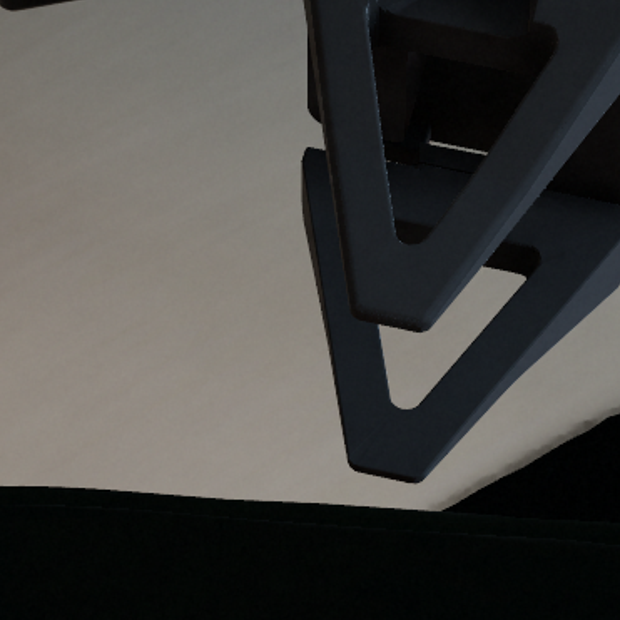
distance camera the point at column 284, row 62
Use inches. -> 44.8
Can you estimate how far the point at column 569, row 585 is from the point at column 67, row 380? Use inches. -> 12.9
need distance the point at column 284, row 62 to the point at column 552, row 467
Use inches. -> 5.6
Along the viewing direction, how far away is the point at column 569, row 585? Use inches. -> 30.6
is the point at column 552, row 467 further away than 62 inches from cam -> no
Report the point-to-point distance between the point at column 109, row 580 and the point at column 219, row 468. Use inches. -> 11.6
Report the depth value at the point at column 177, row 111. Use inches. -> 44.5
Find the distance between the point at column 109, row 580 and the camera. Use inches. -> 30.5
